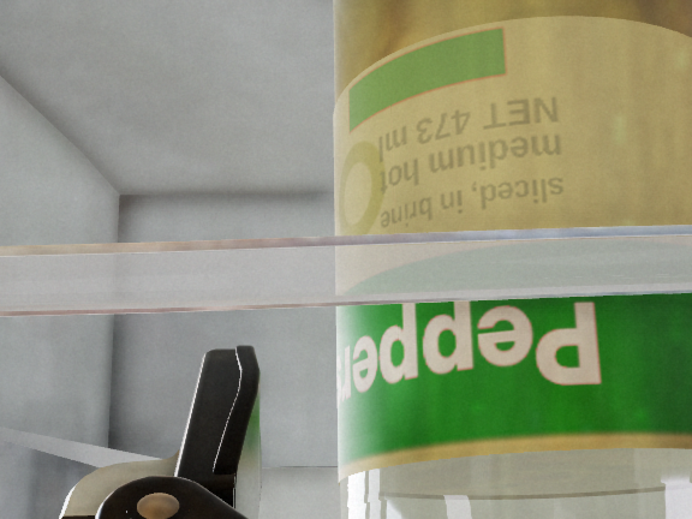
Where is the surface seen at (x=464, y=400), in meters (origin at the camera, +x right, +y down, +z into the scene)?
(0.016, 0.019, 0.149)

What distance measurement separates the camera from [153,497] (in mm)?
109

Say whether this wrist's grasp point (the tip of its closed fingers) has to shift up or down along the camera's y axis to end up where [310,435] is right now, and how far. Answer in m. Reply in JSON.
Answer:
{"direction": "down", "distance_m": 0.037}

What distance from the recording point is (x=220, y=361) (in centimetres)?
14.5

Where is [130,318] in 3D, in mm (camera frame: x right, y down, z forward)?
(-67, 19, 344)

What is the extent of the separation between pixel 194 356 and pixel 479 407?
0.204 m

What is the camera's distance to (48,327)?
29.2cm

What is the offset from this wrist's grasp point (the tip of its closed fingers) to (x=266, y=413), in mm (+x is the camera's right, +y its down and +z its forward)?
(-54, 31, 165)

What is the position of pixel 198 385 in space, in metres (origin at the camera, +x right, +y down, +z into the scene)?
(-0.019, 0.016, 0.140)

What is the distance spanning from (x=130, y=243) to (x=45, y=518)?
215 mm

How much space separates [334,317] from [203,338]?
0.041m

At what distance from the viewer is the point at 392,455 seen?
0.155 m

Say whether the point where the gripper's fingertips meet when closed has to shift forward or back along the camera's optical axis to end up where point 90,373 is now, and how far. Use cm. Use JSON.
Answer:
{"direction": "forward", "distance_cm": 15.1}

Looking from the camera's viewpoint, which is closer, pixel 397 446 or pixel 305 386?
pixel 397 446

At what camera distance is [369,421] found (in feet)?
0.528

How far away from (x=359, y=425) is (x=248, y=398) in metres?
0.034

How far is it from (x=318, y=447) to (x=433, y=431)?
185 millimetres

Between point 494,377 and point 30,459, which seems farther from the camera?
point 30,459

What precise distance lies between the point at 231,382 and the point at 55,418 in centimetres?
16.8

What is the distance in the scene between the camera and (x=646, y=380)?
146 mm

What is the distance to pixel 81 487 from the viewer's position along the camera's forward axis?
12.3 cm

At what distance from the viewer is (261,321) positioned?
34.3 cm

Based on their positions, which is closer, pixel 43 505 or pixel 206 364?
pixel 206 364

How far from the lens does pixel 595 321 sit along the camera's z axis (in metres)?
0.148

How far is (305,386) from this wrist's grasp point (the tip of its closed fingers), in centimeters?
17.4
